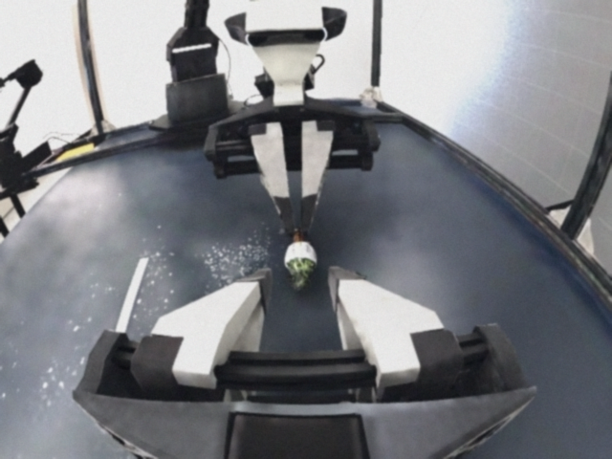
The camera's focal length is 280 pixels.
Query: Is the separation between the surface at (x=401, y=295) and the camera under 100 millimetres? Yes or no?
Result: no
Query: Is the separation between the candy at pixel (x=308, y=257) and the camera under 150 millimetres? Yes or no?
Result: no
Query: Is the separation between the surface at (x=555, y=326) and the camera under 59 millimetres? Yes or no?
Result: no
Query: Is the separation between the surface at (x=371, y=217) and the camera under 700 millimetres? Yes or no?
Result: yes
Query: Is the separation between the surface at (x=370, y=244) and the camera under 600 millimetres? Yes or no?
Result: yes
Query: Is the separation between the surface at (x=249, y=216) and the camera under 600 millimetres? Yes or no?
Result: yes
